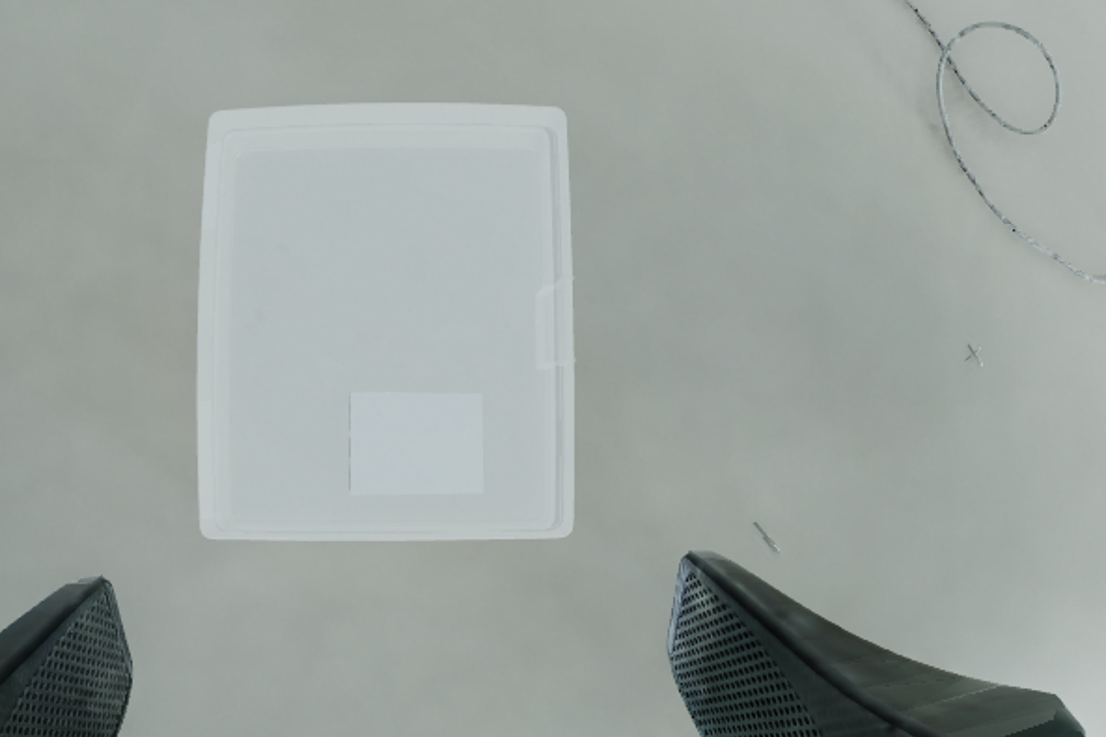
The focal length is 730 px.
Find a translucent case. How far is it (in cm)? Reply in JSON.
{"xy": [381, 222], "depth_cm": 16.7}
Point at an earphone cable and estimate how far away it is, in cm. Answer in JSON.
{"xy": [976, 27], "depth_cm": 16.6}
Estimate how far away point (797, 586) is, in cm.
20.8
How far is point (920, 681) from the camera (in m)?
0.07
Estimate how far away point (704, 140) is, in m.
0.20
